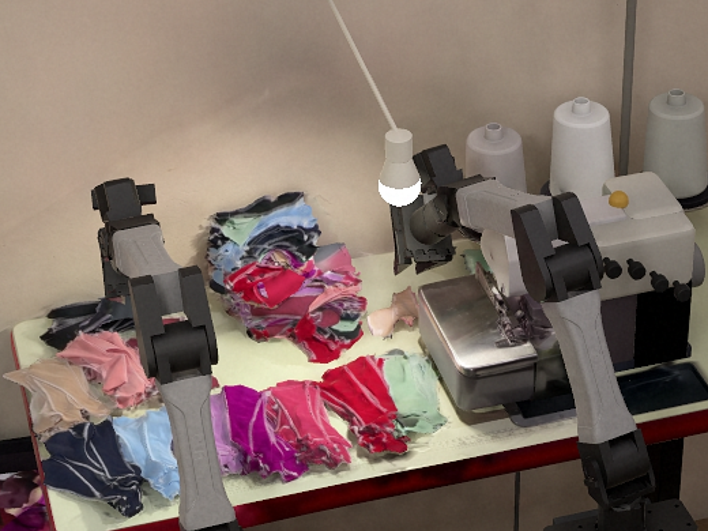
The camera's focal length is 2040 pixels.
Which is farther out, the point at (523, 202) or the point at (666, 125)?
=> The point at (666, 125).
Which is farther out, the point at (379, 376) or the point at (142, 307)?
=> The point at (379, 376).
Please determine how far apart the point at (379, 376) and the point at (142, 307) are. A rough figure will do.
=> About 0.6 meters.
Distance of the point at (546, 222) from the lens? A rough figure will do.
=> About 2.7 meters.
